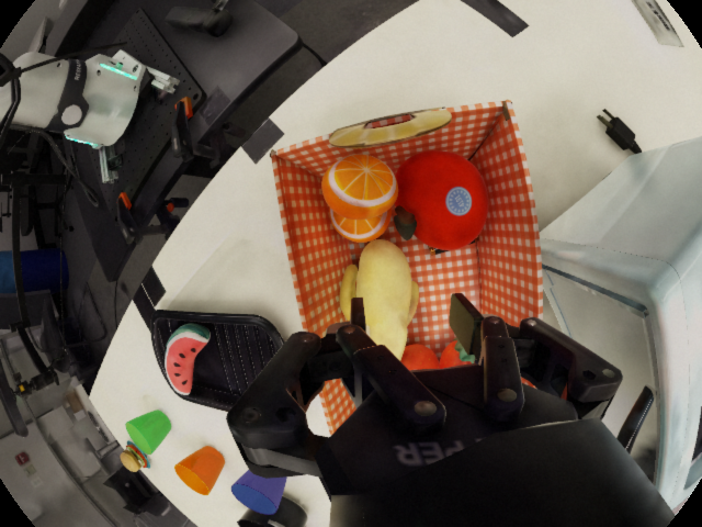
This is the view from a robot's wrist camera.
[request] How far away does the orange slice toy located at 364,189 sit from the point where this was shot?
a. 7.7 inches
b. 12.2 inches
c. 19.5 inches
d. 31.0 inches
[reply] a. 7.7 inches
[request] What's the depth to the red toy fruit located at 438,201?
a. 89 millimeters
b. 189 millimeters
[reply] b. 189 millimeters
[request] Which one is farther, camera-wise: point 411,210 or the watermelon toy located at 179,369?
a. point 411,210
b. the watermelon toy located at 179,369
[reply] b. the watermelon toy located at 179,369
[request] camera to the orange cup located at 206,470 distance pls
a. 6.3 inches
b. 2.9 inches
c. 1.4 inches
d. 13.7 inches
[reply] d. 13.7 inches
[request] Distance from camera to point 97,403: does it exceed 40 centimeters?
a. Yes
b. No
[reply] a. Yes
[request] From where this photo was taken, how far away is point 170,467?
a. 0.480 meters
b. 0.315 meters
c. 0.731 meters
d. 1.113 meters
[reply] a. 0.480 meters
